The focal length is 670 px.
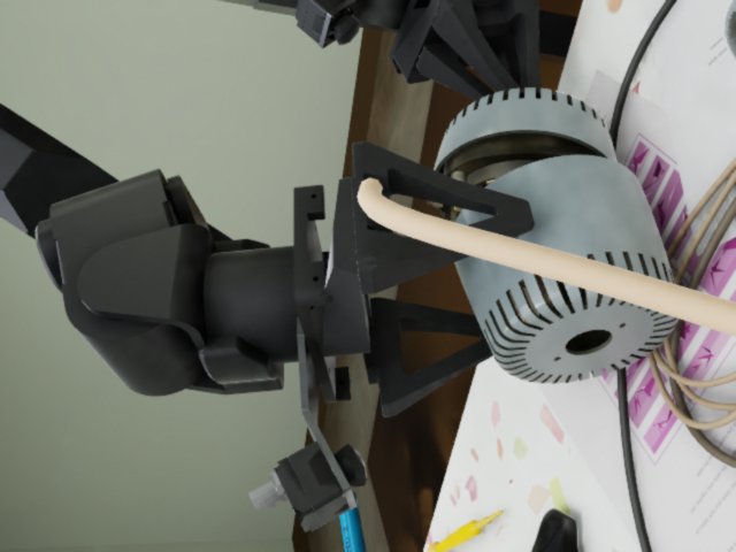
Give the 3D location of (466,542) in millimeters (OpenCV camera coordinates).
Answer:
(77, 209, 526)

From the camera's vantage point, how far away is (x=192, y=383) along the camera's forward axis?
1.107ft

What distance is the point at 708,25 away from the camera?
316 millimetres

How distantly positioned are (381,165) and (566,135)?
0.10 meters

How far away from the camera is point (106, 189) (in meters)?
0.34

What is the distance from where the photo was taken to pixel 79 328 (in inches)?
11.58

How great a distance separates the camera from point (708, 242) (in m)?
0.30

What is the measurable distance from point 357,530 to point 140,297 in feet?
1.98

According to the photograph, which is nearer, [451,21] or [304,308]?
[304,308]

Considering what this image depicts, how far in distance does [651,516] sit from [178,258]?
0.26 meters

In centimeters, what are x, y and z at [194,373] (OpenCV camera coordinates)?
(-8.6, 4.8, 33.3)

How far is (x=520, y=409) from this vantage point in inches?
18.42

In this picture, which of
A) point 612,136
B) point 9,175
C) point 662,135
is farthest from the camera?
point 9,175

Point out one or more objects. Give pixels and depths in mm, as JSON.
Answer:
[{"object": "small yellow screwdriver", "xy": [457, 538], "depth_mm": 527}, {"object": "beige power cord", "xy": [664, 391], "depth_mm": 317}]

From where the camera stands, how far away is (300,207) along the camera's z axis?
29.5 cm

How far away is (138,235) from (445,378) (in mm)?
173

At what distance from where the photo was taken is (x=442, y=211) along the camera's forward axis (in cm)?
39.1

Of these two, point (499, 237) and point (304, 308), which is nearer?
point (499, 237)
